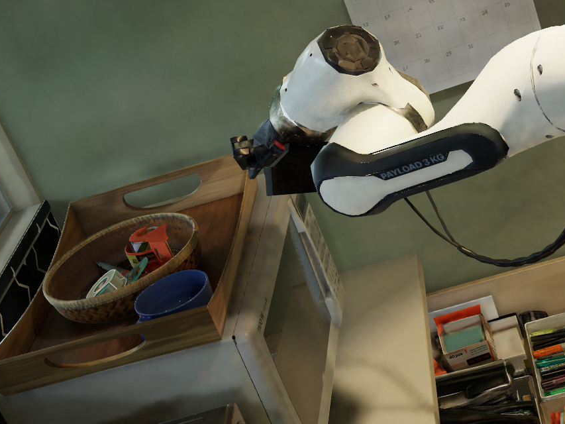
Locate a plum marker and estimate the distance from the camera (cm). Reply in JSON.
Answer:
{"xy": [555, 381], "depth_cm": 182.7}

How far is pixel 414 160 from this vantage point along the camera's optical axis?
1129mm

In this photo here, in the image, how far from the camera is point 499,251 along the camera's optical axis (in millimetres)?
2055

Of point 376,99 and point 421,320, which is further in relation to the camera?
point 421,320

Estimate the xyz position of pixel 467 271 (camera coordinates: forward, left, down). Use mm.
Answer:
(2080, -359, 115)

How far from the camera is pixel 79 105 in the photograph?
77.67 inches

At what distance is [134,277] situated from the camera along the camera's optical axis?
1.566 m

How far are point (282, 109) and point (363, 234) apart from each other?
78.7 cm

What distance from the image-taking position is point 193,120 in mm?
1971

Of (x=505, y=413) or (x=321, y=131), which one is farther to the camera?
(x=505, y=413)

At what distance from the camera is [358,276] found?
6.770 ft

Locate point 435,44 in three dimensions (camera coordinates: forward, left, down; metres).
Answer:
(1.858, -0.265, -0.290)

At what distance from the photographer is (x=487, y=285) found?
2.026m

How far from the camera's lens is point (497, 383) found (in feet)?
6.036

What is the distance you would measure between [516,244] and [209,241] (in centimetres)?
66.5

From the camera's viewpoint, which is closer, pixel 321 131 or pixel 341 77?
pixel 341 77

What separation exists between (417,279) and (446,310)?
0.352 feet

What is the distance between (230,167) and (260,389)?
48.1 centimetres
